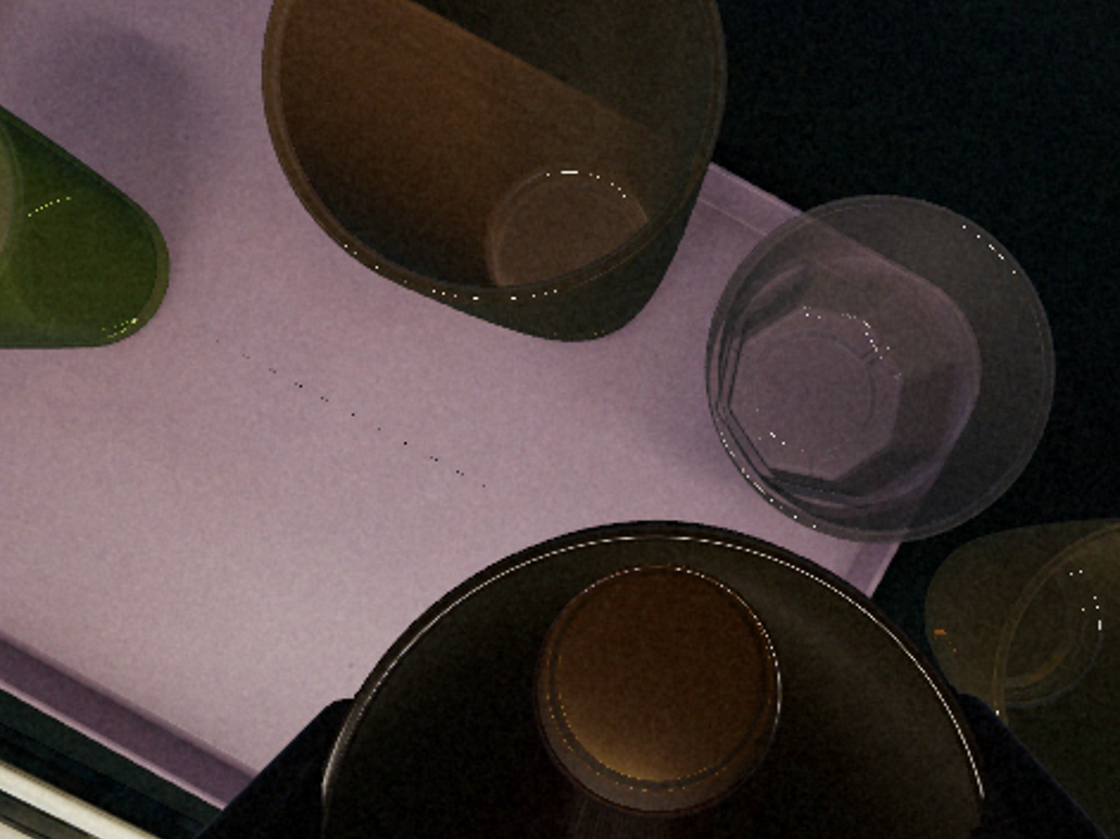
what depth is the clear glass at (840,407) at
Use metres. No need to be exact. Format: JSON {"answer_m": 0.27}
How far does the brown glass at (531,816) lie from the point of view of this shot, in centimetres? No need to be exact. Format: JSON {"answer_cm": 14}
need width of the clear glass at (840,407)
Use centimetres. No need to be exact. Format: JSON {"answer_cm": 8}
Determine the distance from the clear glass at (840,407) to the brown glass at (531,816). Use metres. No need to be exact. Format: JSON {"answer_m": 0.18}
